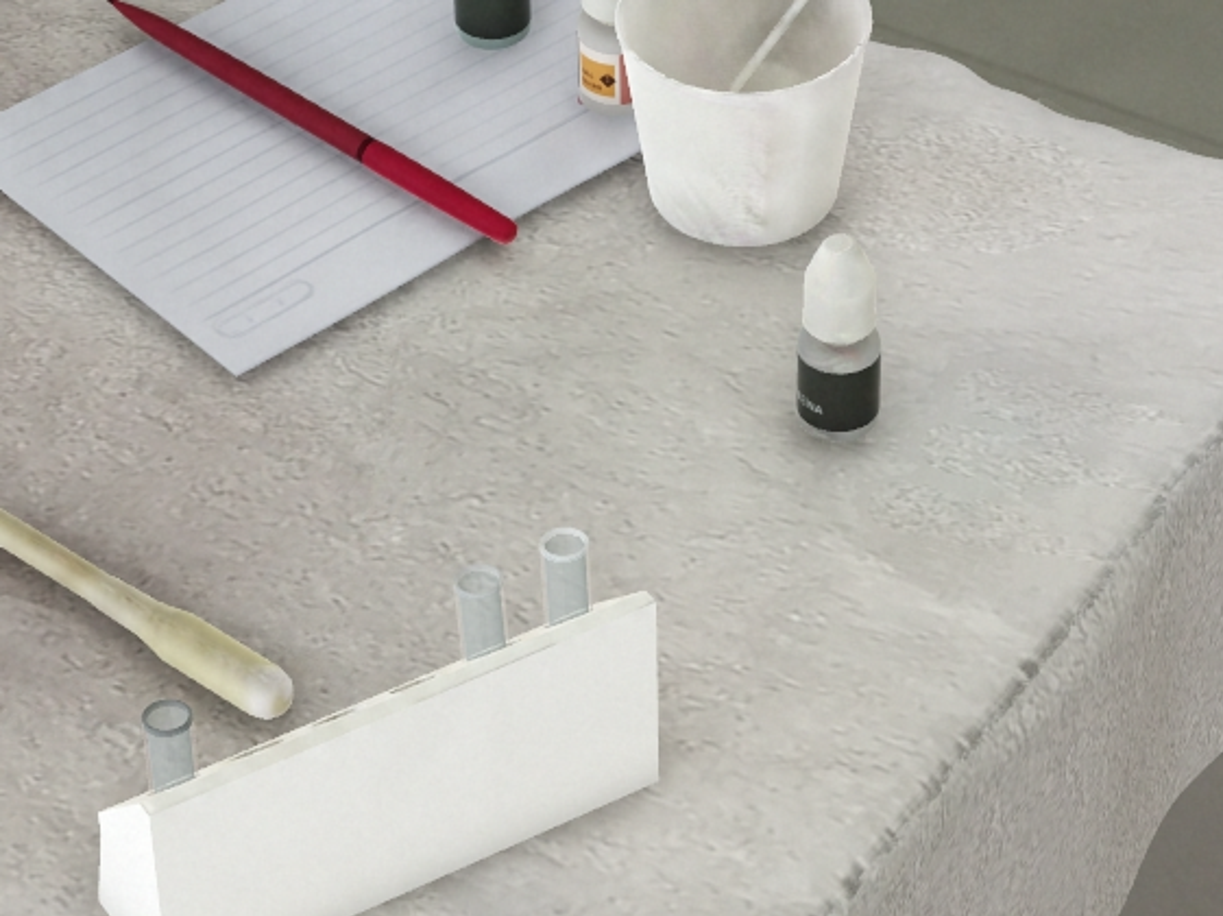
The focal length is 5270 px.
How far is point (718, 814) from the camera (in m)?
1.287
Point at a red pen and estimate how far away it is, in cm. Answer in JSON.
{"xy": [227, 66], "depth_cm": 148.9}
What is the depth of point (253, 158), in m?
1.470
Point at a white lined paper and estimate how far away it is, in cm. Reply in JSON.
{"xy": [151, 186], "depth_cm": 146.1}
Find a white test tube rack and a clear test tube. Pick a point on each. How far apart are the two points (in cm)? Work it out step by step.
White test tube rack: at (585, 718), depth ≈ 126.4 cm
Clear test tube: at (485, 594), depth ≈ 124.1 cm
Gap in the image plane ≈ 3.8 cm
Depth gap = 126.4 - 124.1 = 2.3 cm
Distance = sqrt(gap in the image plane^2 + depth gap^2) = sqrt(3.8^2 + 2.3^2) = 4.4 cm
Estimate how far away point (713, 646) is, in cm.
133.1
